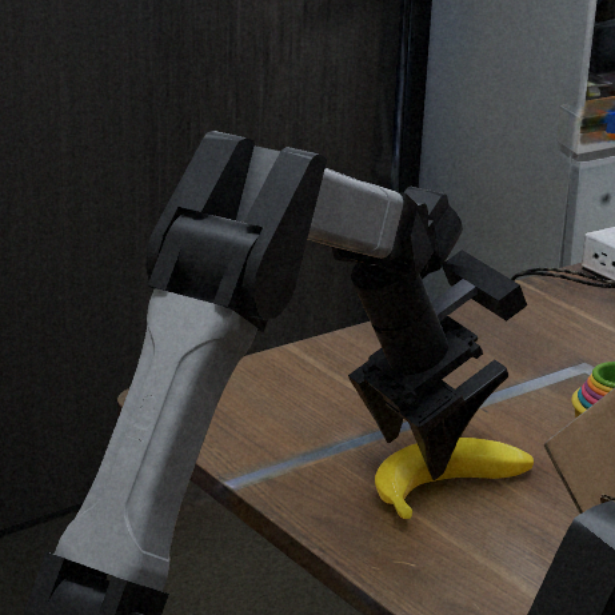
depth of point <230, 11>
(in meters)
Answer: 2.92
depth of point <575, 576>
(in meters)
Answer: 0.58
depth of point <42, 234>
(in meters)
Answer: 2.84
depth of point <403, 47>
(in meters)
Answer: 3.19
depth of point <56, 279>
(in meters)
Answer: 2.89
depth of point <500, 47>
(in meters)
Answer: 3.09
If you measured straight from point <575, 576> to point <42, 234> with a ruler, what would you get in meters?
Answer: 2.34
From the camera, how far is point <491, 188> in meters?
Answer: 3.20
